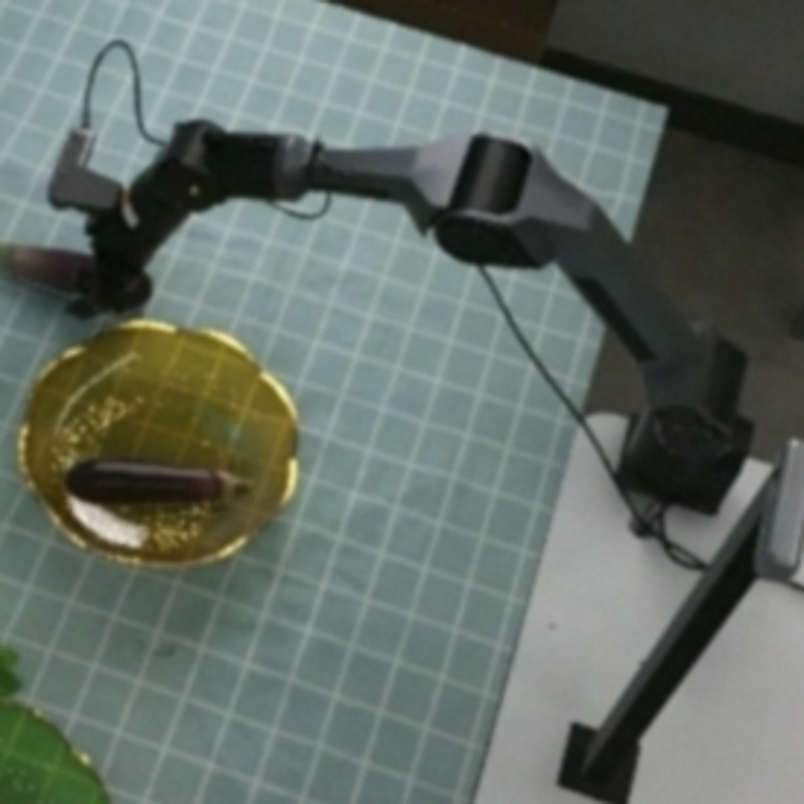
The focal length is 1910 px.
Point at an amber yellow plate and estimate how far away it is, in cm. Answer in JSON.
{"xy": [156, 404], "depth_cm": 175.7}
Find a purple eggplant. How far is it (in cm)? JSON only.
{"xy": [133, 478], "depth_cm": 167.1}
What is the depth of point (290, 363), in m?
1.793
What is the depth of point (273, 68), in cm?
199.2
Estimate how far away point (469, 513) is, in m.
1.715
